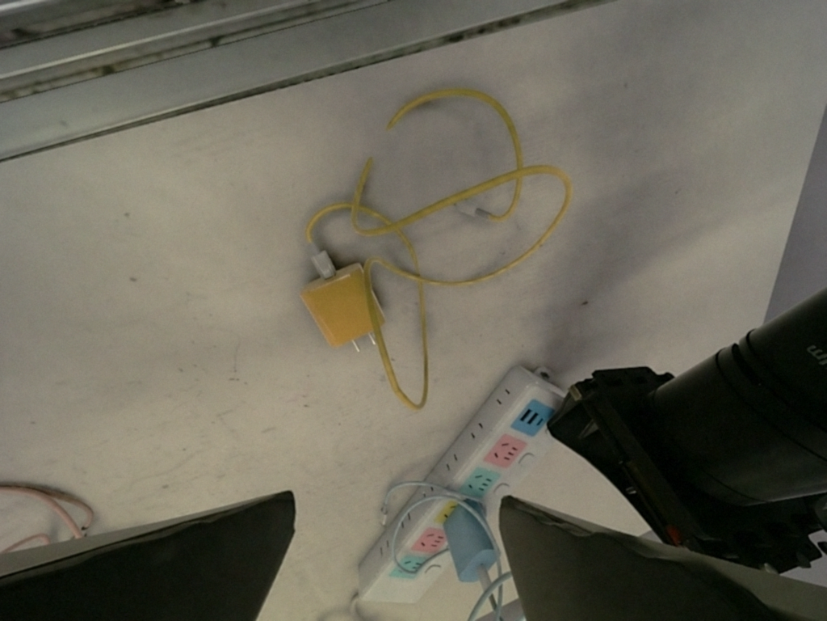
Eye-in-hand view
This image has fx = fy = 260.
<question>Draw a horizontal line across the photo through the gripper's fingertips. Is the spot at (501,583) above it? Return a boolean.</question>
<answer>False</answer>
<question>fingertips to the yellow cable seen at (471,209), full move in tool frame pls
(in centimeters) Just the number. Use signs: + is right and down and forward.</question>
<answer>(+4.3, -9.3, +12.0)</answer>
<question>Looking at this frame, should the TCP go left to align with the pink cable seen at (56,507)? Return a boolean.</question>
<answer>True</answer>
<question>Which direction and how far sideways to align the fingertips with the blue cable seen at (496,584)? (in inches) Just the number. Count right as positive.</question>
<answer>+2.2</answer>
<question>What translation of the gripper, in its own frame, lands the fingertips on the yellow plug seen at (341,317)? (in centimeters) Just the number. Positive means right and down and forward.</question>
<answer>(-4.2, -2.4, +10.0)</answer>
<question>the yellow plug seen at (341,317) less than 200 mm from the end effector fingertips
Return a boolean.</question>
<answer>True</answer>
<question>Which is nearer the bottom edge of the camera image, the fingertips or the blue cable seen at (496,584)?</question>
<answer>The blue cable seen at (496,584)</answer>
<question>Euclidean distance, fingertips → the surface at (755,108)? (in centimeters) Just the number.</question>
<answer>39.0</answer>
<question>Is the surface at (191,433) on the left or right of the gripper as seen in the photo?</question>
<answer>left</answer>
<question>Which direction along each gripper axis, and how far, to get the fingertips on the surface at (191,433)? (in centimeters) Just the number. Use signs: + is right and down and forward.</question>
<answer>(-16.8, +7.2, +11.0)</answer>
